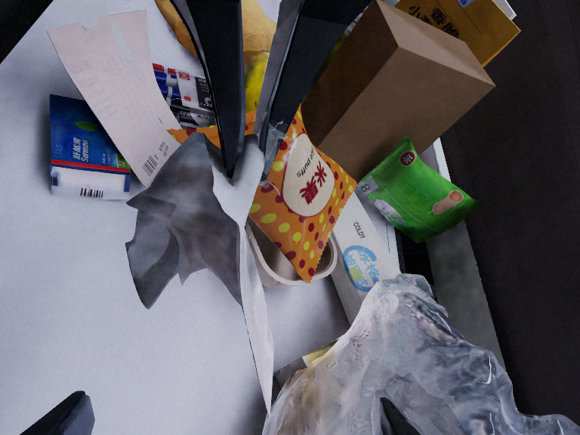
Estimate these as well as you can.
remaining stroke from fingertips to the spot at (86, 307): 25 cm
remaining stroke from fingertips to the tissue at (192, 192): 12 cm
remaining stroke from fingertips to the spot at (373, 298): 30 cm
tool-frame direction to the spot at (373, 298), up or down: Down
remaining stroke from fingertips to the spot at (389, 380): 20 cm
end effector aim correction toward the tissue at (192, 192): Left by 3 cm, up by 2 cm
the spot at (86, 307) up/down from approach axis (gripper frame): Down by 14 cm
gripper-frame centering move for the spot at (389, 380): Right by 10 cm, down by 18 cm
